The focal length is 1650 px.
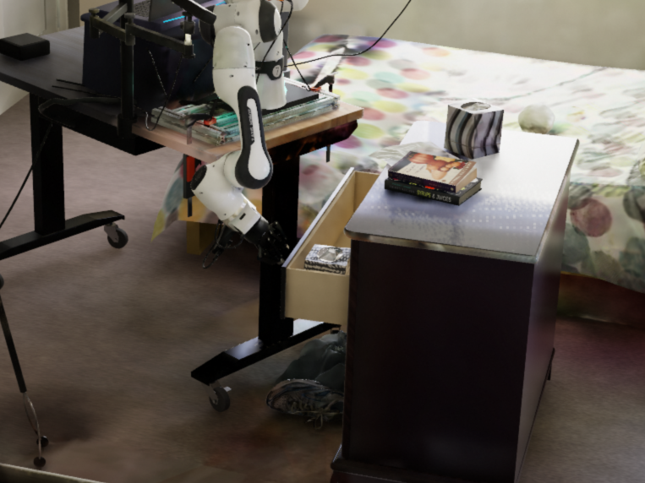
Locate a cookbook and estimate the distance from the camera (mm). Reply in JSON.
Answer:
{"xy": [434, 166], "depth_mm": 4392}

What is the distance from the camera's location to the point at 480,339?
416.1 cm

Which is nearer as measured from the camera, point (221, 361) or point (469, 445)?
point (469, 445)

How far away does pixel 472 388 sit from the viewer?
4218 millimetres

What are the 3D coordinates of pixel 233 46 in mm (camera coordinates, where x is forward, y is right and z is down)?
(4244, -228, -503)

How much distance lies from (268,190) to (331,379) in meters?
0.586

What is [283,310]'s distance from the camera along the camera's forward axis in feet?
14.155

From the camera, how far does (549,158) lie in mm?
4660

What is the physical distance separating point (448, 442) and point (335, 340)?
809 mm

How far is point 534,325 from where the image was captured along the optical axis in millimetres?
4287

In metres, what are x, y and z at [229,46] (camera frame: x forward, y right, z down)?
(4.244, -0.239, -0.501)

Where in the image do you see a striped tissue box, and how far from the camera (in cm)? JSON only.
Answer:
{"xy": [464, 134], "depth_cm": 462.2}

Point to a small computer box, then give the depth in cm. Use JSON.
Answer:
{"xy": [26, 47], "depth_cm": 523.1}

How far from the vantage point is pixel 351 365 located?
14.038ft

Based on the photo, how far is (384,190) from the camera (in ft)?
14.382

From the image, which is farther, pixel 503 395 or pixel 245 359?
pixel 245 359

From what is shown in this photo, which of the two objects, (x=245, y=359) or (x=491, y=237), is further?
(x=245, y=359)

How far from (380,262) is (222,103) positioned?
2.798 ft

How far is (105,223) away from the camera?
5856 mm

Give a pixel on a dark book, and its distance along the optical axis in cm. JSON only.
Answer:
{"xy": [390, 184], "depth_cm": 437.5}

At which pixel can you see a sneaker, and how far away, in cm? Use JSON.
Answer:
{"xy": [289, 391], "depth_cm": 480.5}

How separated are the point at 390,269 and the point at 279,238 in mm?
369
